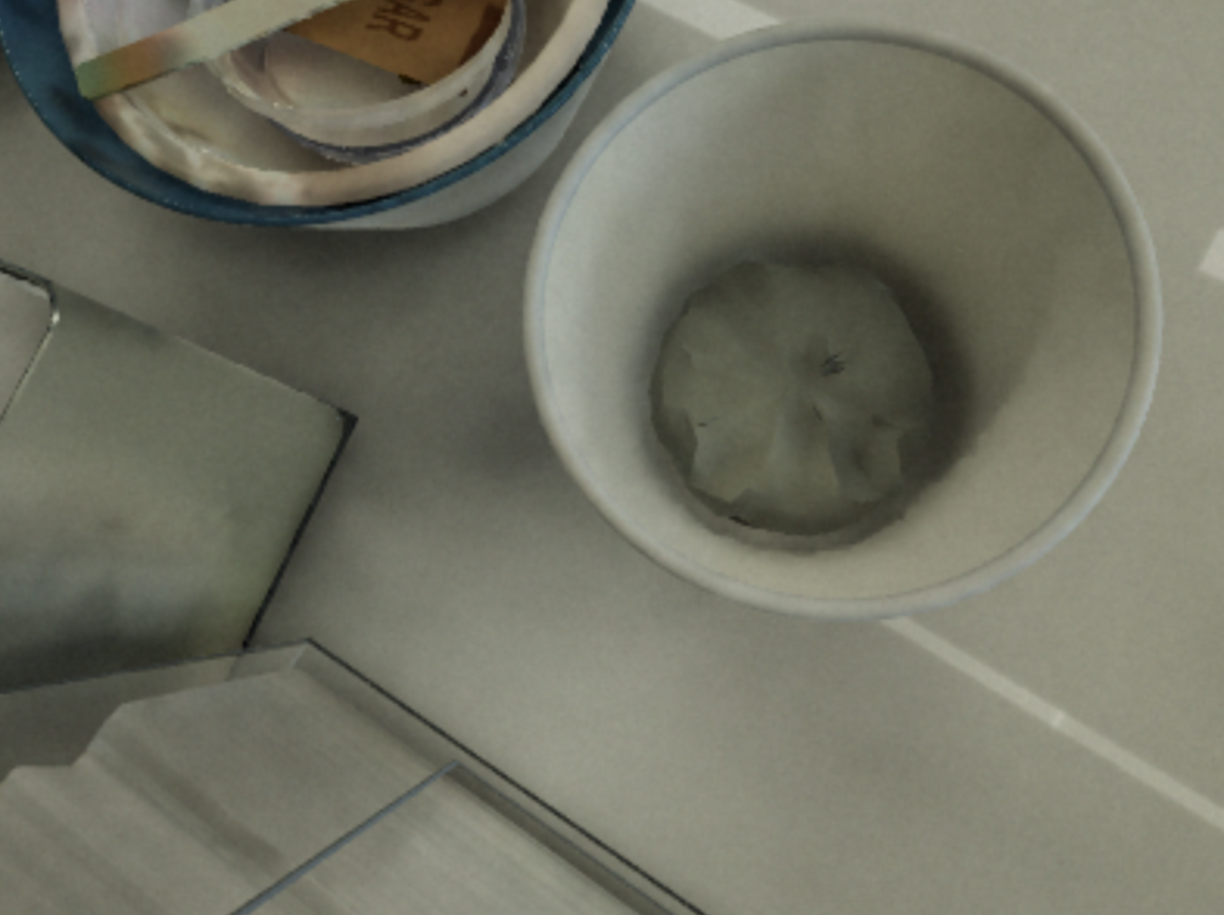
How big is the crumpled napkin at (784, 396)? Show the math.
Real size: about 6.0 cm
Edges: (648, 396), (940, 396)
Size in pixels = 940 - 648 = 292 px
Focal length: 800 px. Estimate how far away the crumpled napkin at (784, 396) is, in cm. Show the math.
Depth = focal length * real size / size in pixels = 800 * 6.0 / 292 = 16.4 cm
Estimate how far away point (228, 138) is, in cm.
23.8
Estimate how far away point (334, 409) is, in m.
0.24
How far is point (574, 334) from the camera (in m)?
0.13
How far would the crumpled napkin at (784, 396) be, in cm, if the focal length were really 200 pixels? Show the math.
Depth = focal length * real size / size in pixels = 200 * 6.0 / 292 = 4.1 cm
